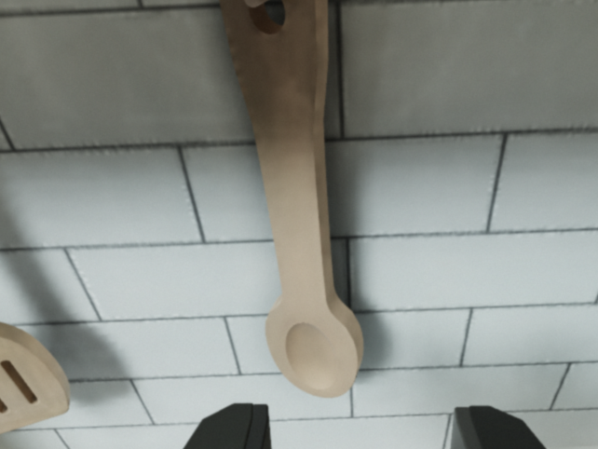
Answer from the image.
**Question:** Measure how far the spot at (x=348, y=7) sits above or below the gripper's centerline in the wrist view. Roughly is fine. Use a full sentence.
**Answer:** In the eye-in-hand camera, the up/down gap between the gripper's aim and the spot at (x=348, y=7) is 0.08 m up.

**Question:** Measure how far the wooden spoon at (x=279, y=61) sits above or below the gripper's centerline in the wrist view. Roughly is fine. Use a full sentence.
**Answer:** In the eye-in-hand camera, the up/down gap between the gripper's aim and the wooden spoon is 0.07 m up.

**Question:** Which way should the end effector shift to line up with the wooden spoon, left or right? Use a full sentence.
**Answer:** Horizontally, the wooden spoon is offset from the gripper to the left.

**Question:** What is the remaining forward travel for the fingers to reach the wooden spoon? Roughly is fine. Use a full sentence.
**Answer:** The wooden spoon lies ahead of the gripper tips, along the gripper axis, by 0.04 m.

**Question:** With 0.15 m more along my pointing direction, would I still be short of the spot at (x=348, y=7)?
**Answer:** no

